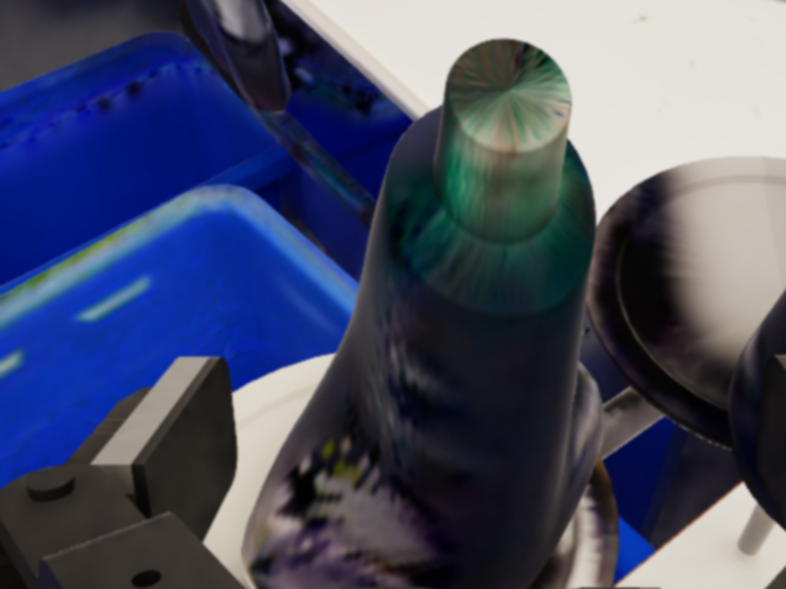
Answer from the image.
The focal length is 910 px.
To reach the spot at pixel 409,398, the hand has to go left.
For the fingers to line up with the thread cone @ 456,433, the hand should shift 0.3 inches left.
To line the gripper up with the spot at pixel 479,259, it needs to move 0.1 inches left.
The side-to-side move that centers the gripper on the spot at pixel 465,141 is 0.2 inches left.
To bring the jaws onto the thread cone @ 456,433 vertically in the wrist view, the gripper should travel 0.7 inches down.
